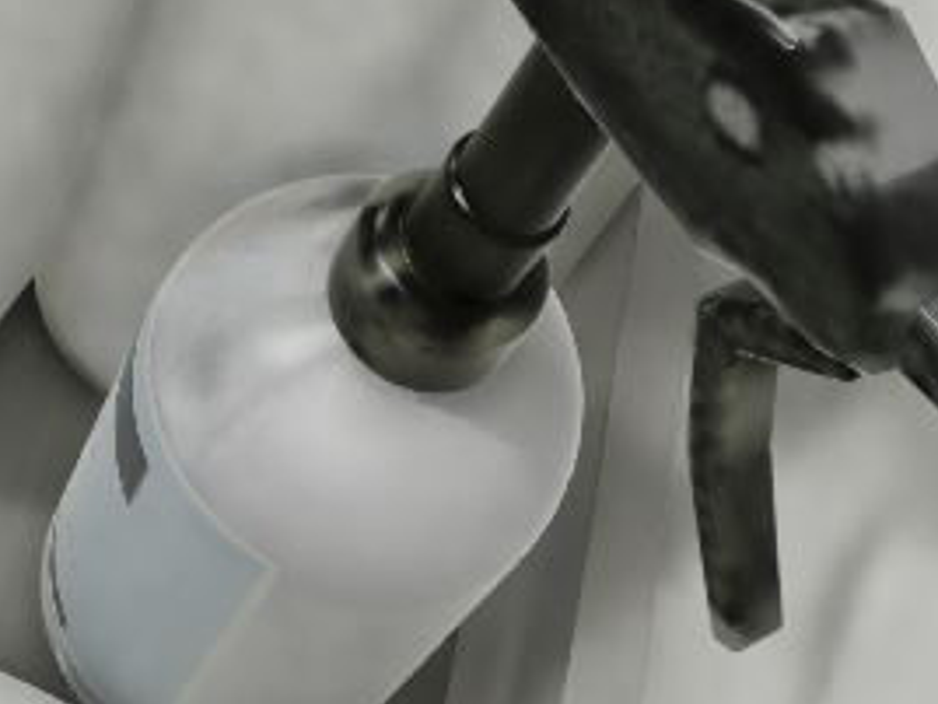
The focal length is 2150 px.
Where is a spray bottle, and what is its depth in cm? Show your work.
Position in the image: (225, 558)
Edges: (122, 367), (475, 608)
Size in the image = √((475 - 122)² + (608 - 367)²) = 427 px
Real size ≈ 8.8 cm
Distance = focal length × real size / size in the image = 2150 × 8.8 / 427 = 44.3 cm
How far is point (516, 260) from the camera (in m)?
0.38
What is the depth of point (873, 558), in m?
0.38
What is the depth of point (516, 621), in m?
0.52
